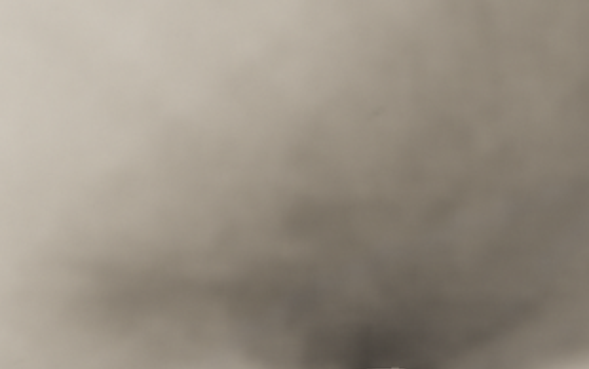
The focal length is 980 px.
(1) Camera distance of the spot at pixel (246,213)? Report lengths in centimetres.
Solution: 10.2 centimetres
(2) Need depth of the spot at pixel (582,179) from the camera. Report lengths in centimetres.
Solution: 10.1 centimetres
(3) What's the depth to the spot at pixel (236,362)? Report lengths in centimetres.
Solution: 12.4 centimetres
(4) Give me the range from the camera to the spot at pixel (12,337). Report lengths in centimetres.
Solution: 11.7 centimetres
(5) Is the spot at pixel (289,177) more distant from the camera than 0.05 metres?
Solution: yes
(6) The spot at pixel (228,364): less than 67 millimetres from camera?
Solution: no
